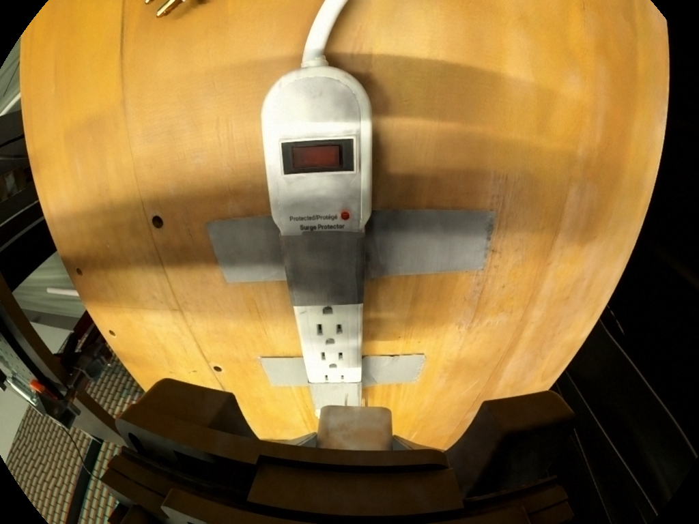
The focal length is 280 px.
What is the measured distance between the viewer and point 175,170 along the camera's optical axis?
0.140 m

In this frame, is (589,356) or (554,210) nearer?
(554,210)

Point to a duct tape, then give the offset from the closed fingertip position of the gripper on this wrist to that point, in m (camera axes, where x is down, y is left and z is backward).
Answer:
(327, 265), offset (-0.100, 0.013, -0.012)

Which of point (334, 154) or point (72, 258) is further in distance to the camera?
point (72, 258)

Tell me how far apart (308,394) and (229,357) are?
0.303 feet

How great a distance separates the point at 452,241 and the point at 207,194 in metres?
0.160

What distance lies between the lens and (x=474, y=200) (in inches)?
6.31

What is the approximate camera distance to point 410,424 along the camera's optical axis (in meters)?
0.322

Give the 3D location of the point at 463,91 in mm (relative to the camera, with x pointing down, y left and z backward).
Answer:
(-95, -63, -124)

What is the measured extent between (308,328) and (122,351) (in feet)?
0.824

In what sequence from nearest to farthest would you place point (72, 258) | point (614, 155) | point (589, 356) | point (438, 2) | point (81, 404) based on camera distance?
point (438, 2)
point (614, 155)
point (72, 258)
point (81, 404)
point (589, 356)

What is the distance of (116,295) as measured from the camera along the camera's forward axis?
0.616ft

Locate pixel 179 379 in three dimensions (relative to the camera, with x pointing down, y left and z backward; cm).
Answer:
(13.4, 19.5, -25.3)

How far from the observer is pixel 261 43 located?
10.7 cm

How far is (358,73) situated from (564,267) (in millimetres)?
226

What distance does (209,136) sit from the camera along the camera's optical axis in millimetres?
132

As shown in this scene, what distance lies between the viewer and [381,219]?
0.164m

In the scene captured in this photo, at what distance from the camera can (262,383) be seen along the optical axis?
25.3cm

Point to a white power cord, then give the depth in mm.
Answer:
(324, 25), 91 mm

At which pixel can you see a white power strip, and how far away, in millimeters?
(288, 116), 104 millimeters
